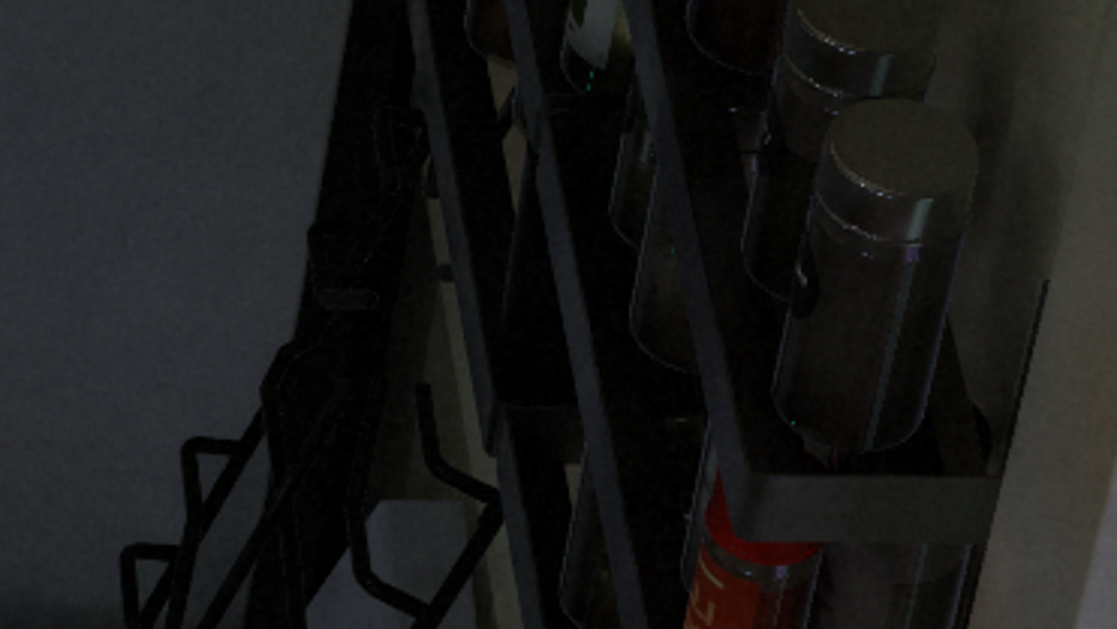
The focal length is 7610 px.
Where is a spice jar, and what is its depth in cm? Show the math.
Pixel: (862, 266)
Edges: (841, 451), (911, 99)
Size in the image = √((911 - 841)² + (451 - 99)²) = 359 px
Real size ≈ 10.2 cm
Depth = focal length × real size / size in the image = 7610 × 10.2 / 359 = 216.2 cm
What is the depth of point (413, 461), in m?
3.176
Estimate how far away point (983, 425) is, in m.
2.139
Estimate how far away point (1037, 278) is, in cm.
211.0
